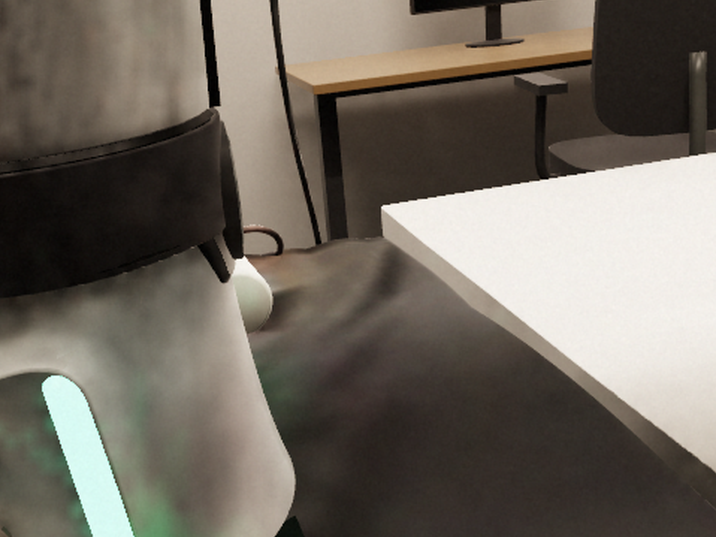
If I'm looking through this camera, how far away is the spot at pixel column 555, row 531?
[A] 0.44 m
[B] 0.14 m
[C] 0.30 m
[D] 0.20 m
C
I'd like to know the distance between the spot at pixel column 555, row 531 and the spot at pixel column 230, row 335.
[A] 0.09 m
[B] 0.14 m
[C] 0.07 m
B
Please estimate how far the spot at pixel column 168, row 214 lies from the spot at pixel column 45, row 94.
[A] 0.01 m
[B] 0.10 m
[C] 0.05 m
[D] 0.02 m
C
